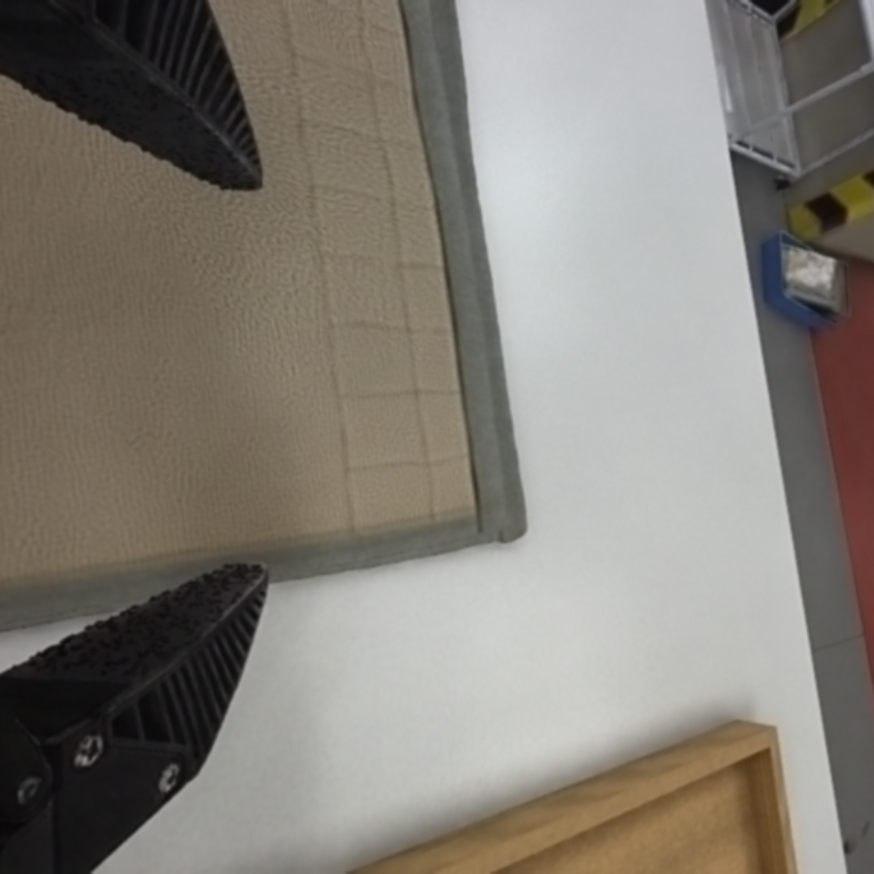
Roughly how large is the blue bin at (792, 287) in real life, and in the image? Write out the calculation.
Physical size ~ 29.2 cm
Edge pixels: (761, 261), (849, 305)
Size in pixels = sqrt((849 - 761)**2 + (305 - 261)**2) = 98 px
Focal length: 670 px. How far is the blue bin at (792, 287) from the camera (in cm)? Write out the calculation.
Distance from the camera = focal length * physical size / size in pixels = 670 * 29.2 / 98 = 199.6 cm
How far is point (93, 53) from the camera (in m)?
0.11
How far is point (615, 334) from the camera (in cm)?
37.2
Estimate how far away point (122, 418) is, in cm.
21.9
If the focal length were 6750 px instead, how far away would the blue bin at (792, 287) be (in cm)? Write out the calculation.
Distance from the camera = focal length * physical size / size in pixels = 6750 * 29.2 / 98 = 2011.2 cm
